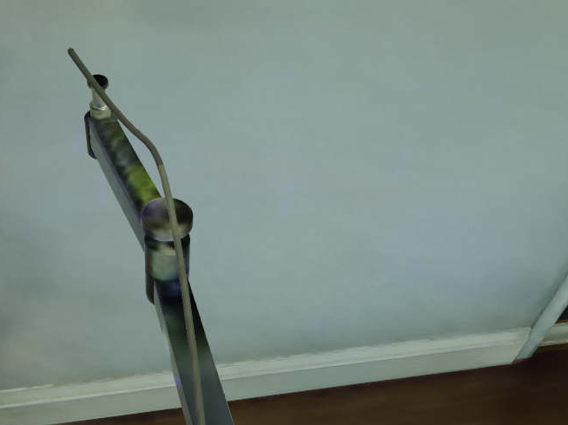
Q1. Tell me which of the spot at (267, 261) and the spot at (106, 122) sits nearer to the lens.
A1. the spot at (106, 122)

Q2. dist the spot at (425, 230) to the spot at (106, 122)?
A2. 0.882 metres

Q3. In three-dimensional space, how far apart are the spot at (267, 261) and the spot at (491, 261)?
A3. 0.485 metres

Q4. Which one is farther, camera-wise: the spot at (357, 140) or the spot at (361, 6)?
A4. the spot at (357, 140)

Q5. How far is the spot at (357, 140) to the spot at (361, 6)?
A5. 0.230 metres

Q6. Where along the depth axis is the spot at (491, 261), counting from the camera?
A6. 1.376 metres

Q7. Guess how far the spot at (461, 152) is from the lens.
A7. 1.124 metres

